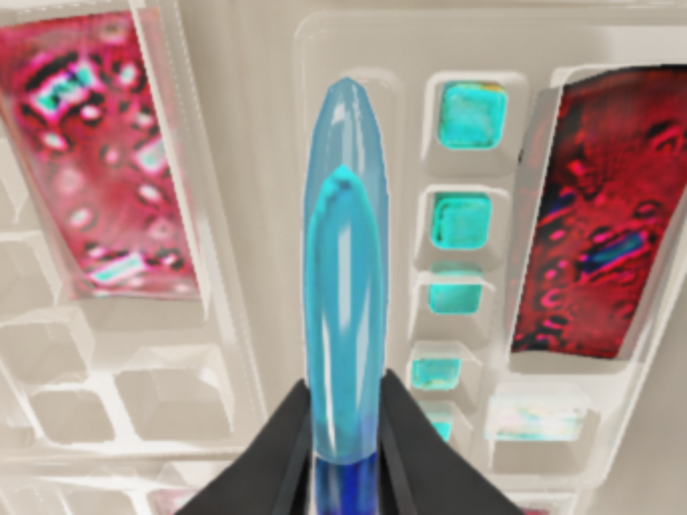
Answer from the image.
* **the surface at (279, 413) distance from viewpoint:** 9.1 cm
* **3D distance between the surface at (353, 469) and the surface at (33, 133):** 10.9 cm
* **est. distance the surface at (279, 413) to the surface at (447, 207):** 7.4 cm
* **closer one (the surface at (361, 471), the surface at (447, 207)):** The surface at (361, 471)
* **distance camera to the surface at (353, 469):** 11.1 cm
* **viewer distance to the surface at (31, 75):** 12.1 cm
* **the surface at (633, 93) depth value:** 12.0 cm
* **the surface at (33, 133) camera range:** 12.6 cm
